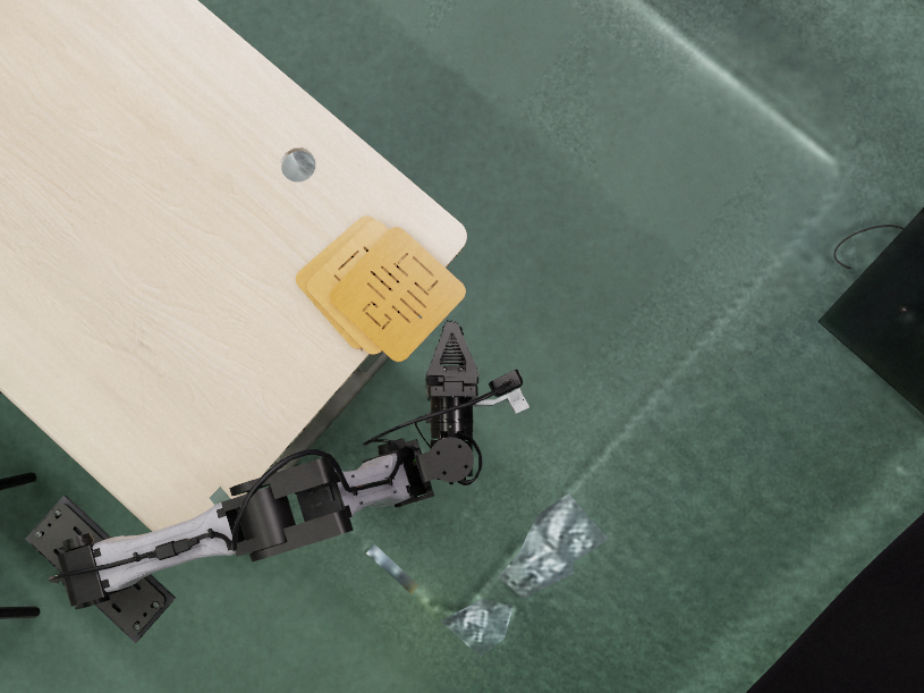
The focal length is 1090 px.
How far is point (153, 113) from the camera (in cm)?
154.9
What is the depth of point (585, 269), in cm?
215.7
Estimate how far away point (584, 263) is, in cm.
215.8
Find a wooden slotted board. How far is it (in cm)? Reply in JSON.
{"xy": [397, 242], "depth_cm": 149.5}
